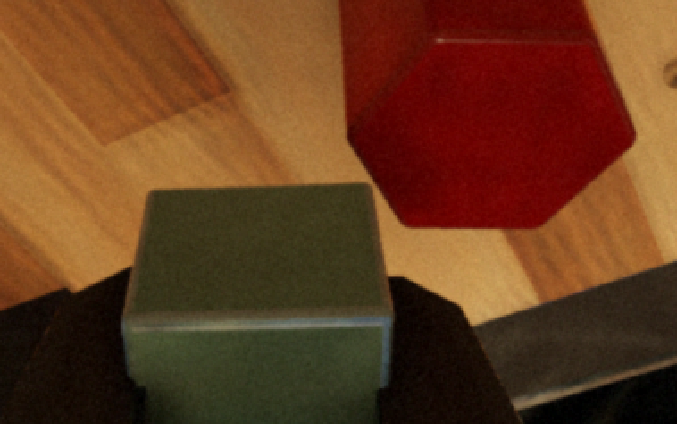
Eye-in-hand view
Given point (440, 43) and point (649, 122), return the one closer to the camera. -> point (440, 43)
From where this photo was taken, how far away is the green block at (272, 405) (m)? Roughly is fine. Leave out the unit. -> 0.12
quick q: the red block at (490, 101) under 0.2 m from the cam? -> yes
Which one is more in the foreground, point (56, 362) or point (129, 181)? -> point (56, 362)
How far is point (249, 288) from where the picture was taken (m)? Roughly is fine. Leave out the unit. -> 0.12
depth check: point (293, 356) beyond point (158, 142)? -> no
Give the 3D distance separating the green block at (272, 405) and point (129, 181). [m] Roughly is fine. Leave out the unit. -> 0.10
